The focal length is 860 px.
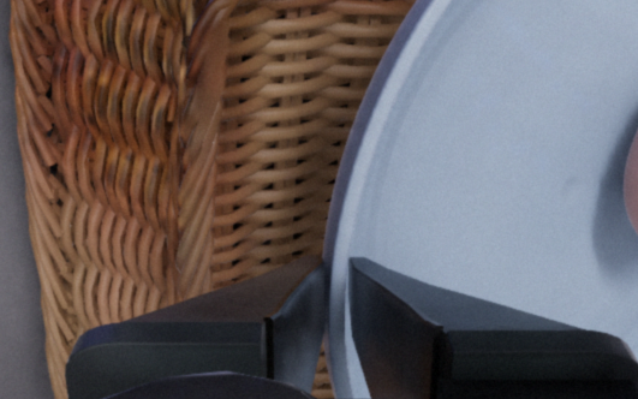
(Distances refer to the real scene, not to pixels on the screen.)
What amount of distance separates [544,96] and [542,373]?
0.128 m

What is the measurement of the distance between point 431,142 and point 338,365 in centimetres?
6.2

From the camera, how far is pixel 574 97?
237mm

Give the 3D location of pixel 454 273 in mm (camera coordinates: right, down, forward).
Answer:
(37, 20, 233)

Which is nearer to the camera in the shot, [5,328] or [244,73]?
[244,73]

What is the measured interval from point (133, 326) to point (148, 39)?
0.382 ft

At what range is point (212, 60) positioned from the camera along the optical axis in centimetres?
20.3

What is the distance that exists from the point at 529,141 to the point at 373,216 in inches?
2.07

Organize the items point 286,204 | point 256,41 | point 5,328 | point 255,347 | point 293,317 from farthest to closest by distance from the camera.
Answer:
point 5,328 > point 286,204 > point 256,41 > point 293,317 > point 255,347

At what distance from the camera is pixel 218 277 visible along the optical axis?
0.229 m

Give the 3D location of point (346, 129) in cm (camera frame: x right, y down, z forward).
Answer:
(0.8, -1.9, 23.9)

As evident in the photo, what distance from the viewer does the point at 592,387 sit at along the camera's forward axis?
11.5 cm

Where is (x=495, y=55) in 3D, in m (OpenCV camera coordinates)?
(0.044, -0.036, 0.216)

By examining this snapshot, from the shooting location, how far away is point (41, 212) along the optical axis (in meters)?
0.253

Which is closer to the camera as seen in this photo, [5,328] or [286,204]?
[286,204]

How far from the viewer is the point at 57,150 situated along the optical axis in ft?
0.815

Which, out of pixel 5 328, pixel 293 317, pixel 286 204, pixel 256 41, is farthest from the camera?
pixel 5 328

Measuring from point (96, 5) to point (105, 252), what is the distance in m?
0.071

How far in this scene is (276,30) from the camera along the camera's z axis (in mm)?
216

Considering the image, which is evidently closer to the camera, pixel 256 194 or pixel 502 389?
pixel 502 389

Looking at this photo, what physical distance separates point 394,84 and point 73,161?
11.6 cm

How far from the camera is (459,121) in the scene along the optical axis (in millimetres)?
216

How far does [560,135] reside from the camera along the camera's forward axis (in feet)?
0.783
